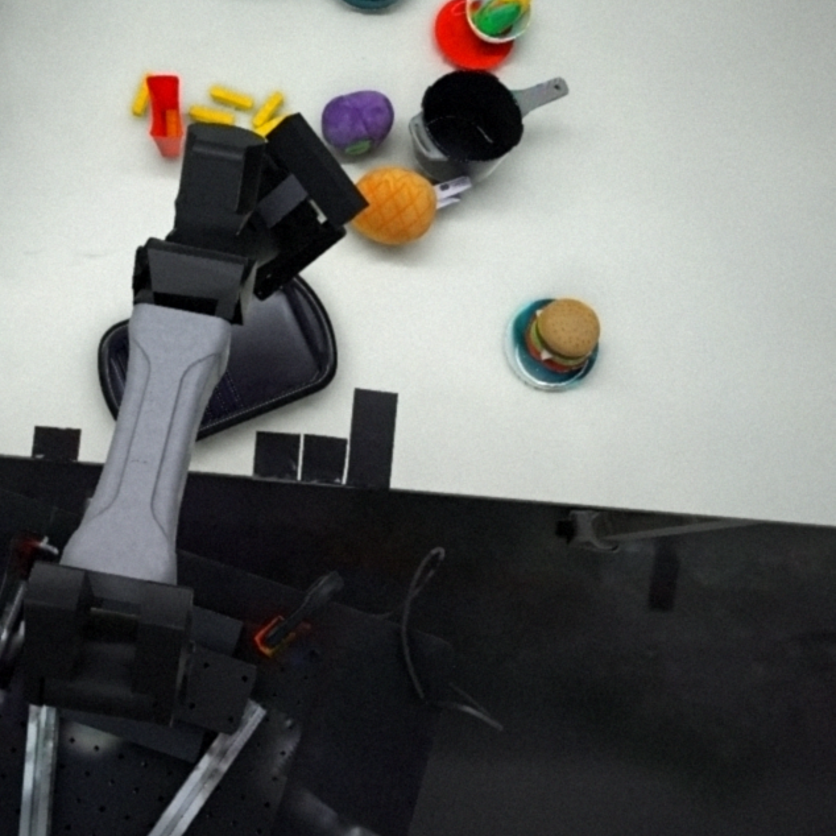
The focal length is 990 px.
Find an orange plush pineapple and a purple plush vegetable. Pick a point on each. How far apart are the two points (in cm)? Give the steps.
Orange plush pineapple: at (400, 187), depth ≈ 107.6 cm
Purple plush vegetable: at (359, 114), depth ≈ 111.6 cm
Difference in the image plane ≈ 10.0 cm
Depth difference = 111.6 − 107.6 = 4.0 cm
Distance = √(difference in the image plane² + depth difference²) = √(10.0² + 4.0²) = 10.8 cm
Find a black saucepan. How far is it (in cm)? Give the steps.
Location: (470, 133)
Edges: (443, 75), (516, 146)
Size in the image = √((516 − 443)² + (146 − 75)²) = 102 px
True size ≈ 11.5 cm
Depth = focal length × true size / size in the image = 990 × 11.5 / 102 = 111.6 cm
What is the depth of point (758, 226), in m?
1.197
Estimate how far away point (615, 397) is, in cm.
113.1
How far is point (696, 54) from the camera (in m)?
1.244
